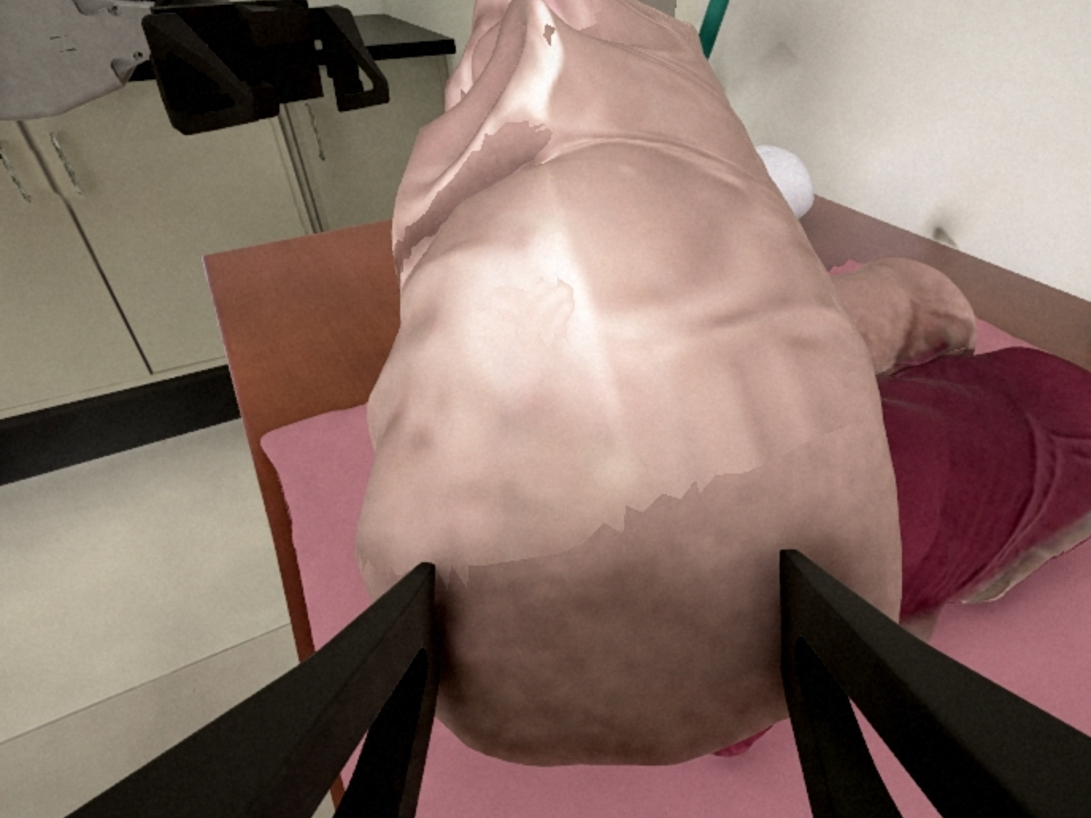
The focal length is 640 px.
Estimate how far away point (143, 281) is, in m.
1.488
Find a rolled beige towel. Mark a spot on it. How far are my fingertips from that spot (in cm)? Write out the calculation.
Where the fingertips would meet: at (608, 582), depth ≈ 11.5 cm
Rolled beige towel: at (604, 354), depth ≈ 12.5 cm
Forward = object depth - fingertip depth = 12.5 - 11.5 = 1.0 cm
Right of the fingertips ≈ -0.1 cm
Down from the fingertips ≈ -4.2 cm
Distance = √(forward² + right² + down²) = √(1.0² + (-0.1)² + (-4.2)²) = 4.3 cm
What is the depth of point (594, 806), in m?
0.280
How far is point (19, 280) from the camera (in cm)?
137.4
